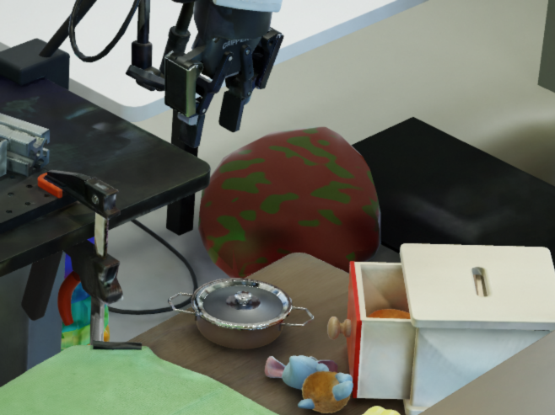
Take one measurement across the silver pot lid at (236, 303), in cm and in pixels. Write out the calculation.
True size ≈ 9.8 cm
Endpoints: (193, 303), (292, 303)
Size in pixels = 292 - 193 = 99 px
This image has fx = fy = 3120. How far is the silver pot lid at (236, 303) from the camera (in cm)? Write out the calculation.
Distance from the camera = focal length × true size / size in pixels = 3120 × 9.8 / 99 = 308.8 cm
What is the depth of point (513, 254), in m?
3.086
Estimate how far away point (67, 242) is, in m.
3.117
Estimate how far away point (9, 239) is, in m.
3.090
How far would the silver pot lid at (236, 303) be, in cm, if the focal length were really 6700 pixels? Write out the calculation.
Distance from the camera = focal length × true size / size in pixels = 6700 × 9.8 / 99 = 663.2 cm
